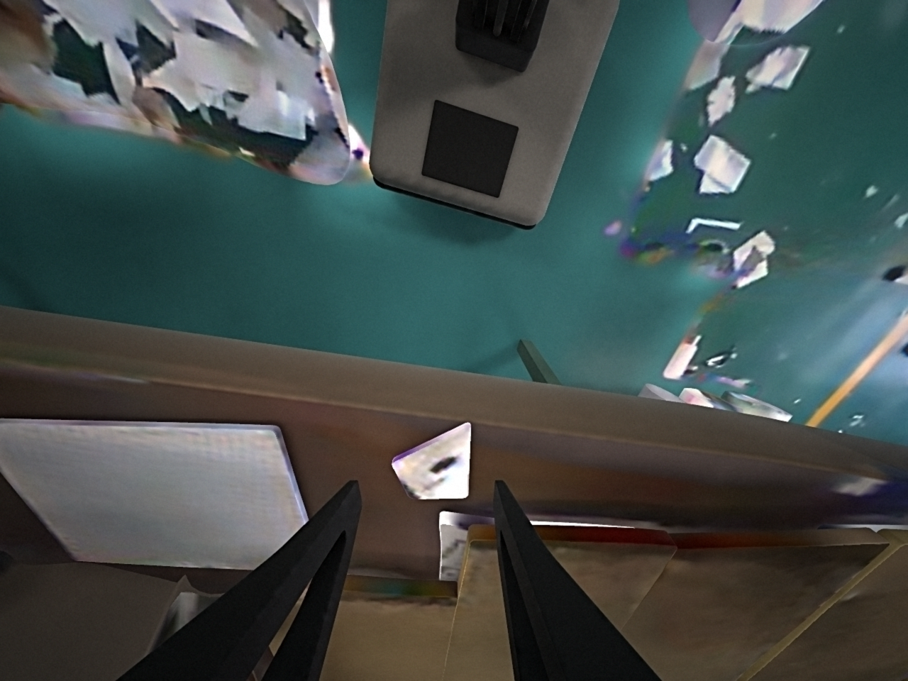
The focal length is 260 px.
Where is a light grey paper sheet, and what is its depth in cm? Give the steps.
Pixel: (189, 472)
Edge pixels: (14, 490), (301, 498)
Span in pixels = sqrt((301 - 14)**2 + (498 - 490)**2) = 287 px
Actual span ~ 12.9 cm
Depth = focal length * actual span / span in pixels = 260 * 12.9 / 287 = 11.7 cm
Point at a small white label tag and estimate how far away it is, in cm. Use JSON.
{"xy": [418, 474], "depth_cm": 11.8}
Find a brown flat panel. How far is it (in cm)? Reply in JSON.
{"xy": [710, 584], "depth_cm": 13.3}
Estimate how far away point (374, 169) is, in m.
0.65
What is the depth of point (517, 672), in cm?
6.9
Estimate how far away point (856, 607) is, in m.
0.14
